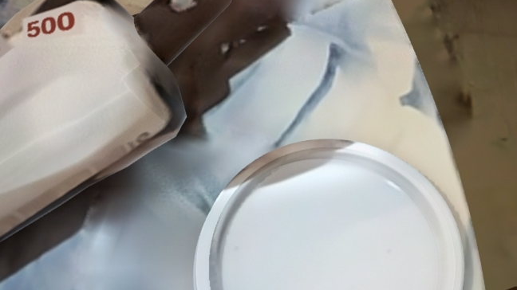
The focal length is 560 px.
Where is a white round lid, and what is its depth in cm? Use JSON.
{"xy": [332, 256], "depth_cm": 25.6}
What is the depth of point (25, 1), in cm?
30.6
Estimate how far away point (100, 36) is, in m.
0.23
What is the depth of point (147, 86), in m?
0.23
